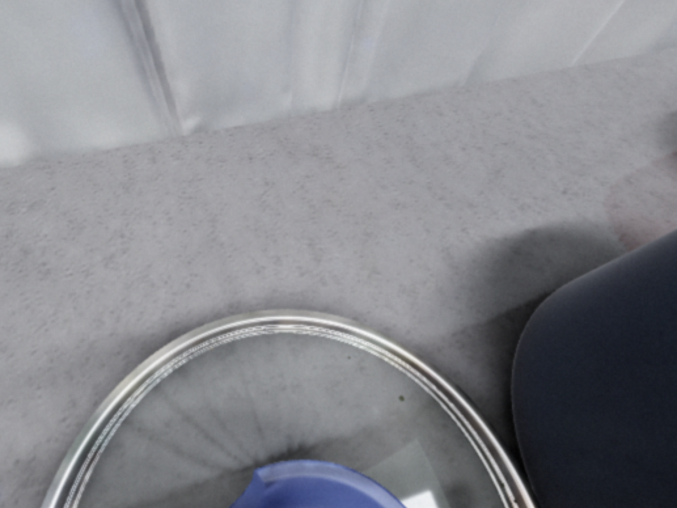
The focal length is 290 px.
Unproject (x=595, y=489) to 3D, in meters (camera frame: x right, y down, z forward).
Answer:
(0.067, 0.068, 0.096)

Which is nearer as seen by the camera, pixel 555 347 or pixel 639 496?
pixel 639 496

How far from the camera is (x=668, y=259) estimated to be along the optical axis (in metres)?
0.110

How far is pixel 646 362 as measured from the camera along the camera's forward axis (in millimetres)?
94

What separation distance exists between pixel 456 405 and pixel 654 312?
62 mm

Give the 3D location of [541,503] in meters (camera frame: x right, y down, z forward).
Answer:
(0.064, 0.088, 0.111)

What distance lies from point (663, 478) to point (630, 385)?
0.82 inches

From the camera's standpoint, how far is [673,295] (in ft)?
0.324

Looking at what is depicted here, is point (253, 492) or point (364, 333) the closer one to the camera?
point (253, 492)

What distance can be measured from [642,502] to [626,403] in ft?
0.075

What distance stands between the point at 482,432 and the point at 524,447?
1.3 cm

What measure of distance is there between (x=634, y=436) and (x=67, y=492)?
169 millimetres

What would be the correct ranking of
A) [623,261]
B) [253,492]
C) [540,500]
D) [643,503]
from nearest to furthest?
[253,492] → [643,503] → [540,500] → [623,261]

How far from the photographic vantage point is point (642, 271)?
0.115 meters

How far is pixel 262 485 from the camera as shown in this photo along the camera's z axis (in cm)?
5.6

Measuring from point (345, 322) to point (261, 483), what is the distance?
0.250 ft

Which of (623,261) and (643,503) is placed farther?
(623,261)

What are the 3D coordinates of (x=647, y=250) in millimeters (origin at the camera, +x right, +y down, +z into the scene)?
(94, 2, 126)

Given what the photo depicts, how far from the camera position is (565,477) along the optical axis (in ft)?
0.341

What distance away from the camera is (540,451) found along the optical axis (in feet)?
0.370

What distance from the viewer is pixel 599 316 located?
116mm

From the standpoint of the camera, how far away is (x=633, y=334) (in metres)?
0.101

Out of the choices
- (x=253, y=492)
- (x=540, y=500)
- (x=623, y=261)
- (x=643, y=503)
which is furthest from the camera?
(x=623, y=261)
